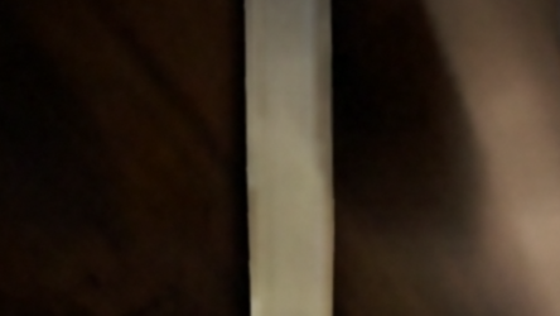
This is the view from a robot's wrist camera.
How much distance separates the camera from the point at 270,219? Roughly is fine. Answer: 11 centimetres.
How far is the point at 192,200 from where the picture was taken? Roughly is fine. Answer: 11 centimetres.
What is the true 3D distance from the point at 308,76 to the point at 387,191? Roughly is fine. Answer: 2 centimetres.
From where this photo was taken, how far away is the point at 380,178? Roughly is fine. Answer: 11 centimetres.
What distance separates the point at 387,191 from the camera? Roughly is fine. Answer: 11 centimetres.
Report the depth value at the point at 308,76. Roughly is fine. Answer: 10 centimetres.
